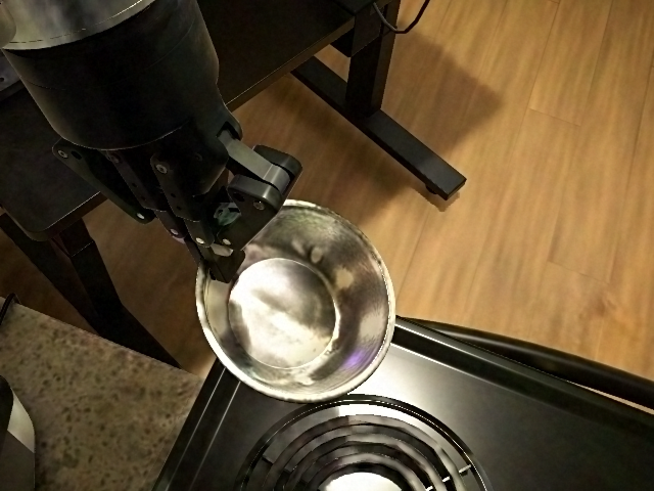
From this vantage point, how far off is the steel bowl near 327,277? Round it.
44 cm
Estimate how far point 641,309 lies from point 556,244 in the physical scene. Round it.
24 cm
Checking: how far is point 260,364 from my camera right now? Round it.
40 cm
